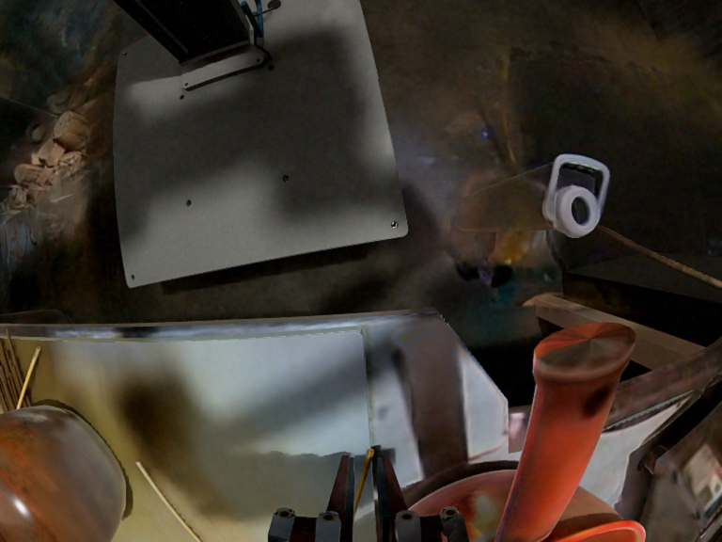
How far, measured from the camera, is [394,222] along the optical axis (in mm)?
522

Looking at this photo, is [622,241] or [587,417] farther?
[622,241]

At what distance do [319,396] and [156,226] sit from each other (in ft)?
1.700

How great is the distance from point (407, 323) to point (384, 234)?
1.137 ft

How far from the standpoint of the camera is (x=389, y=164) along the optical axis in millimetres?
503

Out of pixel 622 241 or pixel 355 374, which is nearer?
pixel 355 374

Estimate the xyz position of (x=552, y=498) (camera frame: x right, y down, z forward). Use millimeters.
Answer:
(69, 82, 79)

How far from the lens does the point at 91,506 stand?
0.119m

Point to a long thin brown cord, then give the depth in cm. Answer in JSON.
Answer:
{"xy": [675, 265], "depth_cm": 40.3}

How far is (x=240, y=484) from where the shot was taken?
18.0cm

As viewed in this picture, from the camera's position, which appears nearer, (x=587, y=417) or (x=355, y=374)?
(x=587, y=417)

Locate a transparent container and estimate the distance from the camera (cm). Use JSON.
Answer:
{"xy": [560, 199], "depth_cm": 40.8}

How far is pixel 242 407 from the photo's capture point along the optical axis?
6.84 inches

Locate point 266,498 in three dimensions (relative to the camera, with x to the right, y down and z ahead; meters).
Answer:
(-0.068, 0.163, 0.181)

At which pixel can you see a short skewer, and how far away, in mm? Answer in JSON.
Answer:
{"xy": [368, 458], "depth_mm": 173}

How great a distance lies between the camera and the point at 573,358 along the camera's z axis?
64mm

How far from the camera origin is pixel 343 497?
0.409 feet

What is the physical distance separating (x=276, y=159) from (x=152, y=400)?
1.404 ft

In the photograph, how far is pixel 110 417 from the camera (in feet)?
0.578

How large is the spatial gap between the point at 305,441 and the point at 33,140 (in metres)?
1.447
